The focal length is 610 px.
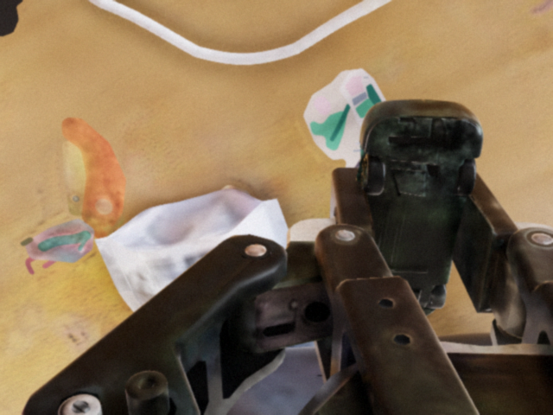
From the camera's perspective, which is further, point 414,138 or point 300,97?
point 300,97

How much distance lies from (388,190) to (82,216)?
0.150m

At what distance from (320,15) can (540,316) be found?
145 mm

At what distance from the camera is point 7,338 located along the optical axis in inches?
11.12

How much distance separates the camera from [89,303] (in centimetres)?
27.2

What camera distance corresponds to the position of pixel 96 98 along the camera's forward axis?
0.230 metres

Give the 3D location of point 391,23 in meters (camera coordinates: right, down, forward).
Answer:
(0.041, -0.065, 0.215)

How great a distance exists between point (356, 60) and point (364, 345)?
0.154 meters

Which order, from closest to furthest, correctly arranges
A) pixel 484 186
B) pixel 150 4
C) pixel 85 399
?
1. pixel 85 399
2. pixel 484 186
3. pixel 150 4

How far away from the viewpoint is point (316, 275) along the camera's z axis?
0.121m

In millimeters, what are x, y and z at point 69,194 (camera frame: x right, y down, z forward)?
(-84, -5, 248)

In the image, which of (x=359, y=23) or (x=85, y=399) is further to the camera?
(x=359, y=23)

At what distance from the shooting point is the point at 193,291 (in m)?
0.106

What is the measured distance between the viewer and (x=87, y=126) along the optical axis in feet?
0.770

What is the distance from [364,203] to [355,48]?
95 millimetres

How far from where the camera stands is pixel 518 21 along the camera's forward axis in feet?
0.701

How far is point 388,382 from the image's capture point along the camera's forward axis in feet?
0.259
